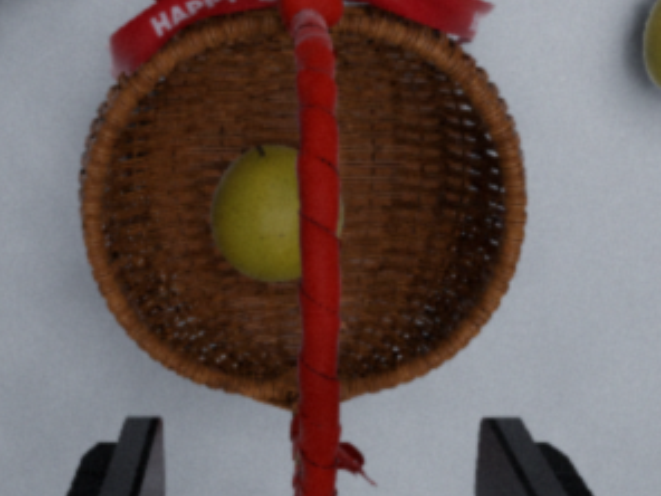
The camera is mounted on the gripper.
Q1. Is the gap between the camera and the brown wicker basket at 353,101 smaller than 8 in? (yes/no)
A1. No

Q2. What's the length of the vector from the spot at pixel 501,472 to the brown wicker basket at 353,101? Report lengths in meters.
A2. 0.263

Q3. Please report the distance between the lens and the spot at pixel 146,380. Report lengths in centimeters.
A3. 44.4

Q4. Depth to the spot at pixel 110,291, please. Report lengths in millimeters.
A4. 331

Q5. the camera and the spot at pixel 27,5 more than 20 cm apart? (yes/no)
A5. Yes

